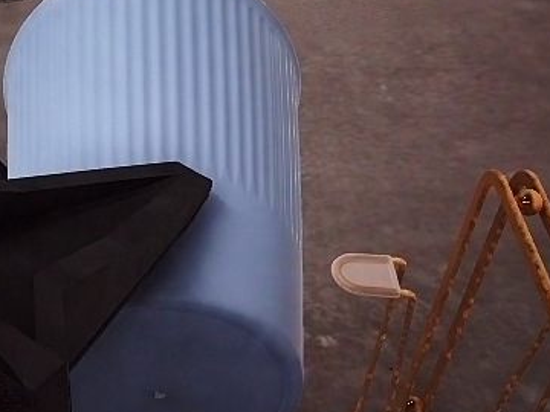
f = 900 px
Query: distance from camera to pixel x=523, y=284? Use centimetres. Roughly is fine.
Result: 56 cm
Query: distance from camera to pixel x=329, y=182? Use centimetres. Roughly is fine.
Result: 61 cm
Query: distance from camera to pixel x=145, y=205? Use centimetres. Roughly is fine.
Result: 16 cm
